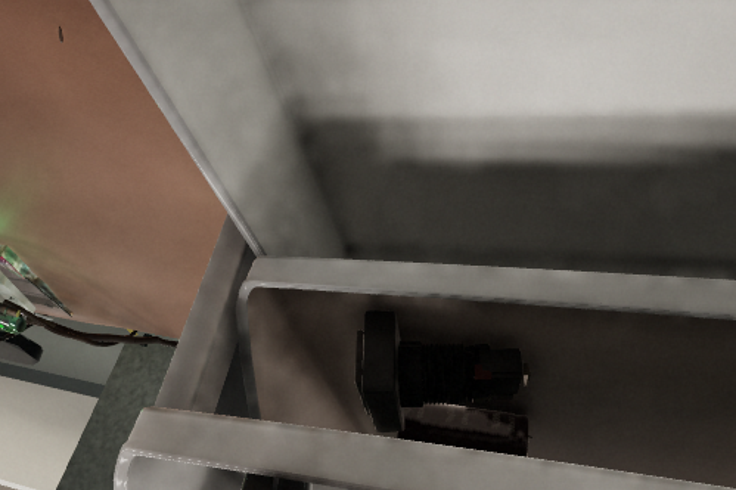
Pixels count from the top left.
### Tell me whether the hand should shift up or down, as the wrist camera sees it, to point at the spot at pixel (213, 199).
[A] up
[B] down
A

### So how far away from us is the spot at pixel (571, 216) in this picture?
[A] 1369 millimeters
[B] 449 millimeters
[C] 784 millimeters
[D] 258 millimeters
D

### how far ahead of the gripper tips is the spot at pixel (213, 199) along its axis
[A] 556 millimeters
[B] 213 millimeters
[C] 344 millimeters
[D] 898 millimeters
C

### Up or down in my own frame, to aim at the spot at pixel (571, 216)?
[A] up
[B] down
A

